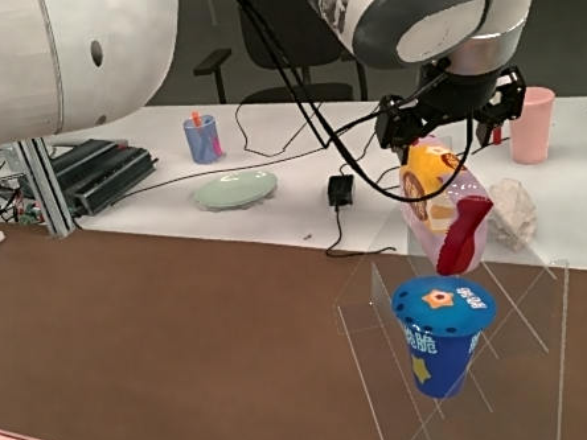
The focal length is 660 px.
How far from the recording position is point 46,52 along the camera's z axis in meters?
0.331

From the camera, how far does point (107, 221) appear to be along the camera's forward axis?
1.487 metres

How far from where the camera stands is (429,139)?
33.08 inches

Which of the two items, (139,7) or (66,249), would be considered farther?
(66,249)

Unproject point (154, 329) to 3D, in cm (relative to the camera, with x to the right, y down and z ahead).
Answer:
(-23.3, 18.3, 109.4)

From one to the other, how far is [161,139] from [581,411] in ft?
4.526

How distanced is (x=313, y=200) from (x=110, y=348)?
1.785 ft

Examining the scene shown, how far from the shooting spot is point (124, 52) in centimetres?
35.3

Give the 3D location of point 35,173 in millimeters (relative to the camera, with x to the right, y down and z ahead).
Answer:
(-540, -97, 1369)

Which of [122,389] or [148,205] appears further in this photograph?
[148,205]

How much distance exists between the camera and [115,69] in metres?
0.355

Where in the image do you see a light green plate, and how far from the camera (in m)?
(234, 193), 1.494 m

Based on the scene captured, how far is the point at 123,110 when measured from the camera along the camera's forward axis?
1.260ft

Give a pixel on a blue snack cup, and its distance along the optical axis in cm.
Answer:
(423, 307), 66.6 cm

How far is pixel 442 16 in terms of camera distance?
1.510 feet

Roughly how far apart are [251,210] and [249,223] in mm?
56

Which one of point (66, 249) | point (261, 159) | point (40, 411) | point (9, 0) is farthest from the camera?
point (261, 159)

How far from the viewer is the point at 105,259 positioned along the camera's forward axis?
4.356ft

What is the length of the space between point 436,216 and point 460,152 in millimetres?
794

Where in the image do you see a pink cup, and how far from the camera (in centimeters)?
[525,132], 134.7 centimeters
